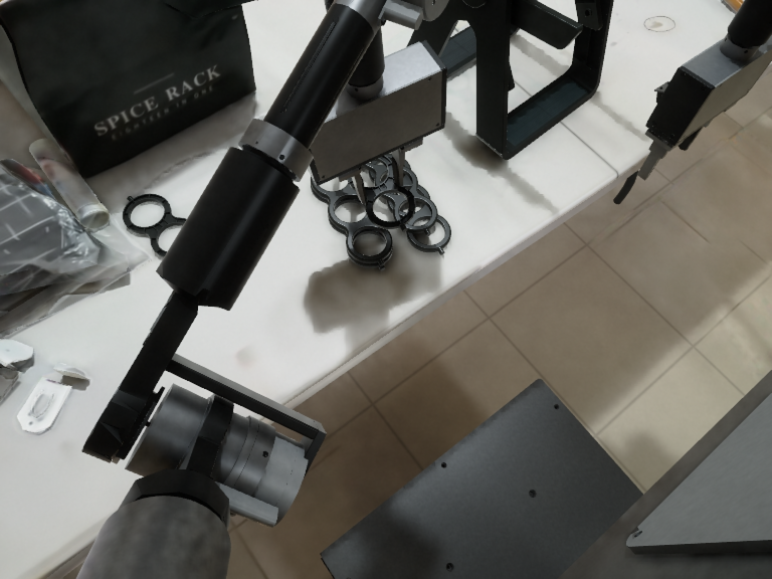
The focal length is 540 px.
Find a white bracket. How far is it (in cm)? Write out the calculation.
Position in the image: (52, 399)
Opposite edges: (28, 398), (59, 413)
Span in pixels = sqrt((59 - 28)^2 + (413 - 398)^2) = 34 px
Actual span ≈ 4.0 cm
Depth = focal length * actual span / span in pixels = 540 * 4.0 / 34 = 63.5 cm
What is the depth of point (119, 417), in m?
0.32
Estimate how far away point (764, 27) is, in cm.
55.6
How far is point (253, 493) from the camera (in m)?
0.35
